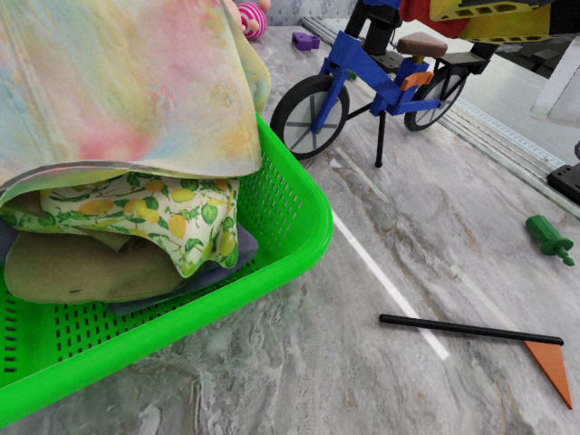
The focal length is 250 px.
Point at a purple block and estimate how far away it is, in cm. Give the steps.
Position in the image: (305, 43)
Edges: (291, 41), (319, 41)
Size in pixels = 319 - 291 = 28 px
True size ≈ 7.5 cm
Depth = focal length × true size / size in pixels = 250 × 7.5 / 28 = 67.0 cm
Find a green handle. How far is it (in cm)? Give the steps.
Position in the image: (553, 243)
Edges: (541, 252), (558, 232)
Size in pixels = √((558 - 541)² + (252 - 232)²) = 26 px
True size ≈ 3.2 cm
Depth = focal length × true size / size in pixels = 250 × 3.2 / 26 = 30.8 cm
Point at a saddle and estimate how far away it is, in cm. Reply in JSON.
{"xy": [420, 47], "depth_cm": 31.9}
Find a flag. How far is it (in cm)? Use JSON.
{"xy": [541, 350], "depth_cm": 25.0}
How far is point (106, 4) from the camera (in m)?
0.19
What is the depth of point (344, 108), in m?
0.34
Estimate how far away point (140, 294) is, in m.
0.19
